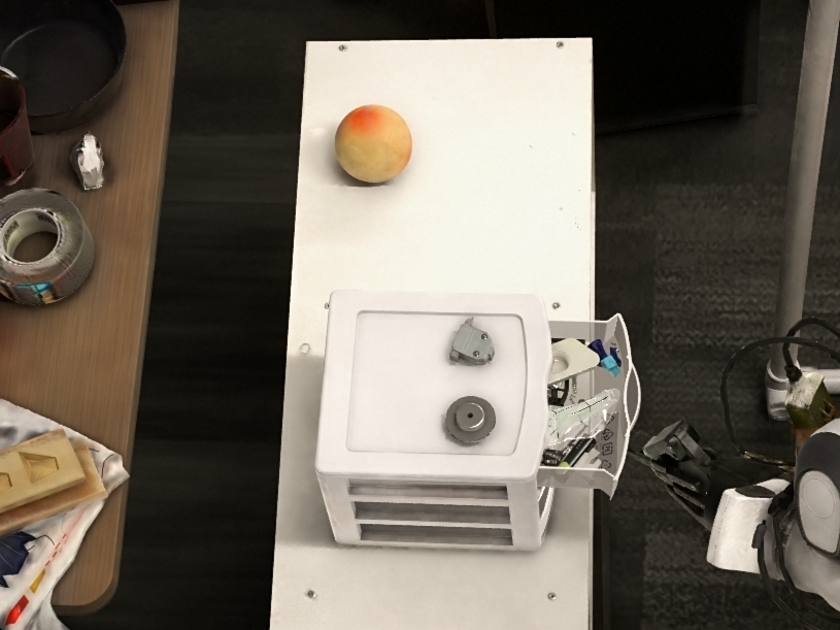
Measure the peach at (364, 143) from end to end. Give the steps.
Actual span ≈ 7.8 cm
Edges: (333, 143), (412, 143)
Span in pixels = 412 - 333 = 79 px
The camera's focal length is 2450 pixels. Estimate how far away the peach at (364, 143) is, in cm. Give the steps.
Depth = focal length × actual span / span in pixels = 2450 × 7.8 / 79 = 241.9 cm
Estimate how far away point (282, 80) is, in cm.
345.1
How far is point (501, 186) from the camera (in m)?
2.444
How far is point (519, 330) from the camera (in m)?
2.187
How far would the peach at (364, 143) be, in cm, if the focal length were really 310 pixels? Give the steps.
Depth = focal length × actual span / span in pixels = 310 × 7.8 / 79 = 30.6 cm
